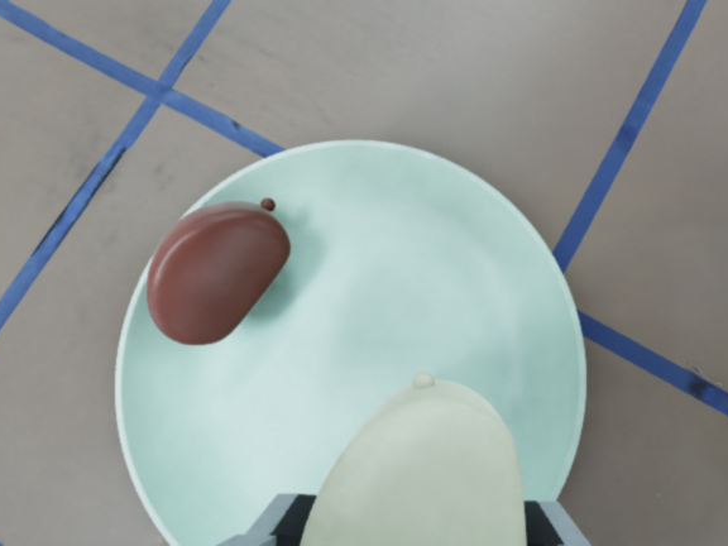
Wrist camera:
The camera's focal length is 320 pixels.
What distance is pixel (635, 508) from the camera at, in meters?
About 0.132 m
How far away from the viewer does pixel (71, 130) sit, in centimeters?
About 21.3 cm
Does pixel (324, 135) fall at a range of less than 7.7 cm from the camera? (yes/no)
No
